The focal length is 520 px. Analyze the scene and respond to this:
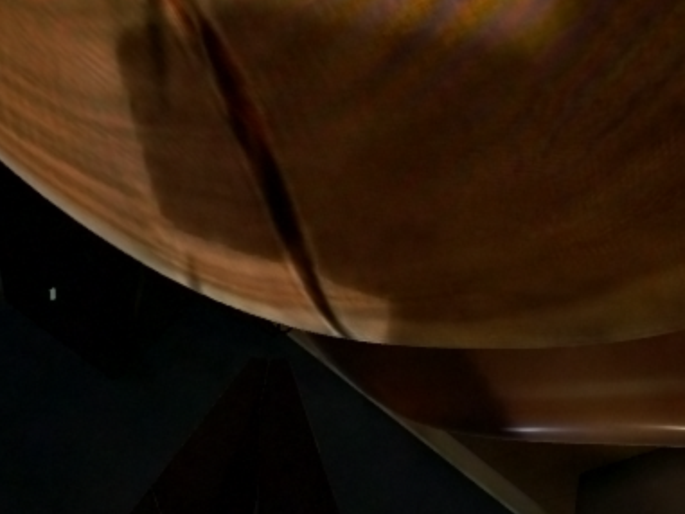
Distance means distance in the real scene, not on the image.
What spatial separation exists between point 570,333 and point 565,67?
0.073 metres

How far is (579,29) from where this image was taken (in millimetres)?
87

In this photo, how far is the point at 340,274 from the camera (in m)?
0.152

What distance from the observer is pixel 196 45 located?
120 millimetres

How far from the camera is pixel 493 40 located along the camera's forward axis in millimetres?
94

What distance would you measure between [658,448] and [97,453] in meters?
0.928

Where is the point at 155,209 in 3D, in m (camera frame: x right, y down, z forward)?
(-0.060, -0.016, 0.167)

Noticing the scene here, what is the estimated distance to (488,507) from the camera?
113.8 centimetres

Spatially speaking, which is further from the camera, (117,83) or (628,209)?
(117,83)

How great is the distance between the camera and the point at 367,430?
3.621 ft

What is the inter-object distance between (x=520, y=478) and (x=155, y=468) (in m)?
0.741

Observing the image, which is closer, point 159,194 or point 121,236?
point 159,194

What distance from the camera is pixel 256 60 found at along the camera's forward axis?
0.380 feet

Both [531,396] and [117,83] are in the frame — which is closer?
[117,83]

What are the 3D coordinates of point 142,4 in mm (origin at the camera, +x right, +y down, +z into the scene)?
(-47, -60, 118)

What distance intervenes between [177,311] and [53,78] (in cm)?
62.3

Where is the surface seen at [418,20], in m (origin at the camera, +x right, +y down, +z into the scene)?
(0.014, -0.046, 0.097)

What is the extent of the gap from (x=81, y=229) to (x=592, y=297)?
474 millimetres

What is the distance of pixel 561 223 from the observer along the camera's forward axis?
114 mm

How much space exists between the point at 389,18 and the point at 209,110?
0.055 meters

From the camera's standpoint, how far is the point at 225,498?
83mm

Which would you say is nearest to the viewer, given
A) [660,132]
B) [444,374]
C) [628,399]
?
[660,132]

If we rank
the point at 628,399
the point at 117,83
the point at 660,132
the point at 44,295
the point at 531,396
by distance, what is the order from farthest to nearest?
the point at 44,295
the point at 531,396
the point at 628,399
the point at 117,83
the point at 660,132
